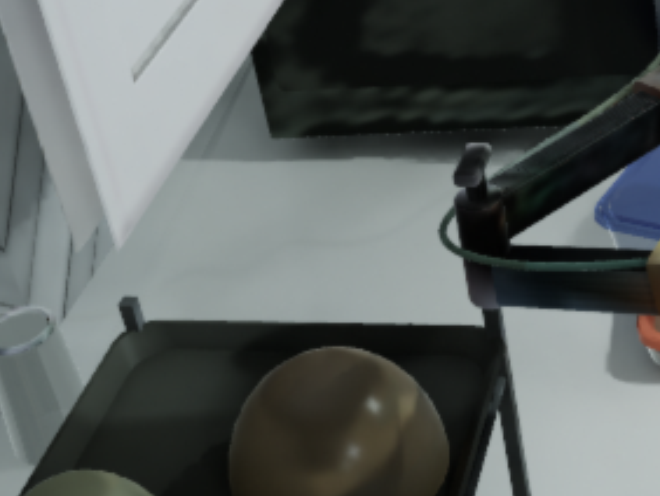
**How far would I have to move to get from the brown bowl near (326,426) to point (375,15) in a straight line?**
0.724 metres

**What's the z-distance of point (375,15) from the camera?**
1.390 metres

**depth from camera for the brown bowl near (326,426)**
0.731 metres

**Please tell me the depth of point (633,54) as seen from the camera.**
1.355 metres

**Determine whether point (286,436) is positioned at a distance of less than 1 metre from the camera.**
Yes

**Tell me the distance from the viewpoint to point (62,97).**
0.719 metres

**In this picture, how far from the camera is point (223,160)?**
1.537 metres

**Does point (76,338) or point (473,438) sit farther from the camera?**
Point (76,338)

